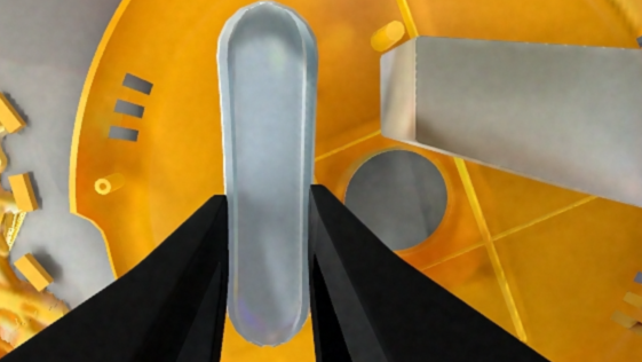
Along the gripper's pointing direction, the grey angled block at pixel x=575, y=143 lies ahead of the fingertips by 1.2 cm.
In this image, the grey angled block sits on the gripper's right.
